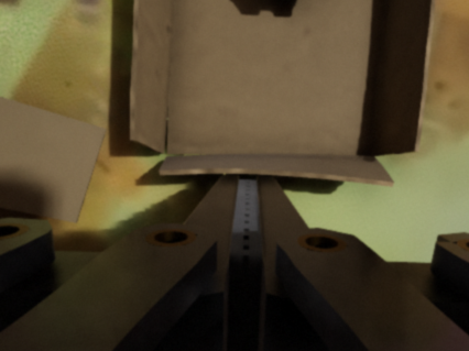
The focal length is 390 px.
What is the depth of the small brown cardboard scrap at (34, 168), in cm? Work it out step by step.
True size ≈ 3.2 cm
Opposite edges: (24, 212), (49, 112)
Apparent size = √((49 − 24)² + (212 − 112)²) = 103 px
Distance = focal length × true size / apparent size = 390 × 3.2 / 103 = 12.1 cm
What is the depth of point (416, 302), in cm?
3.5
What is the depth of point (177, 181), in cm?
12.5
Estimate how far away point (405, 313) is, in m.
0.033
